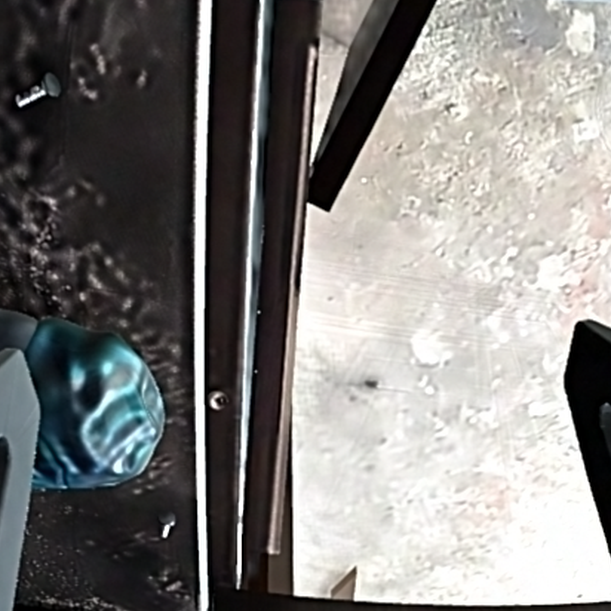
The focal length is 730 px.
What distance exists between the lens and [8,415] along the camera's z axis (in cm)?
10.6

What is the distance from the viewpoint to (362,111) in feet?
1.09

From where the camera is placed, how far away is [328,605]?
1.105 feet

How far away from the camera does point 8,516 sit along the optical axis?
0.339 feet

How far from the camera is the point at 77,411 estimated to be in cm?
19.2

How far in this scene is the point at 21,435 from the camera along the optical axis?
111 millimetres
